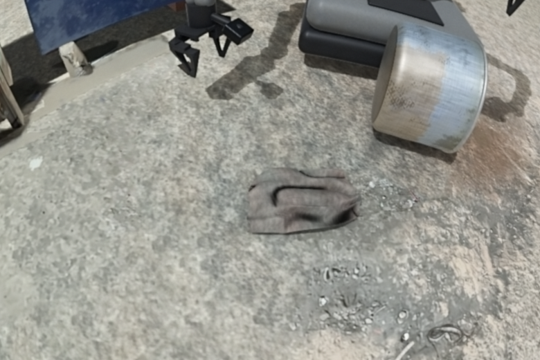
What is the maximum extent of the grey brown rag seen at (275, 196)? 201 millimetres
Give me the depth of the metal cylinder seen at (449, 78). 508 millimetres
